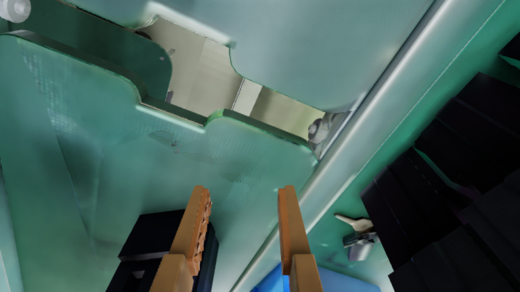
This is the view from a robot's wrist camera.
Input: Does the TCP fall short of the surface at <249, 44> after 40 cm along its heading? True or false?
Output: False
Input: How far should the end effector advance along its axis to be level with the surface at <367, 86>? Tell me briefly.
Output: Looks like 17.6 cm.
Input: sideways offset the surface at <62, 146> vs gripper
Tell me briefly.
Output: Something like 24.9 cm left.
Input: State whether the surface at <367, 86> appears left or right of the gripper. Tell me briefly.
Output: Going by the photo, right.
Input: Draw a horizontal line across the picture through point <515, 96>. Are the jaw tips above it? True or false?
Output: False.
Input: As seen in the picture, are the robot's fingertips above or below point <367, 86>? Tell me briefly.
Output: In the picture, the robot's fingertips are below point <367, 86>.
